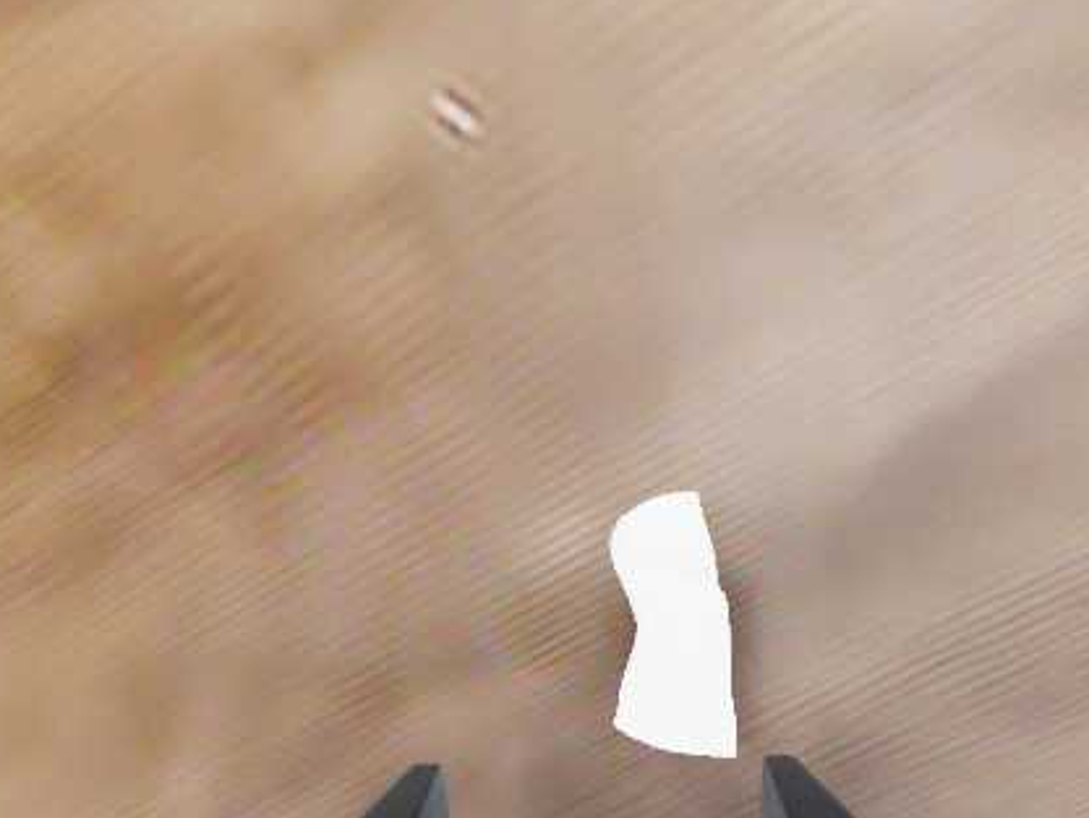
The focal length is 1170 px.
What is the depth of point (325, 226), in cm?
10.7
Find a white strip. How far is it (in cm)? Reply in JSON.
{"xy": [682, 652], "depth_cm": 12.1}
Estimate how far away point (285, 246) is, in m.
0.108
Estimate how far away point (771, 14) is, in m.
0.099
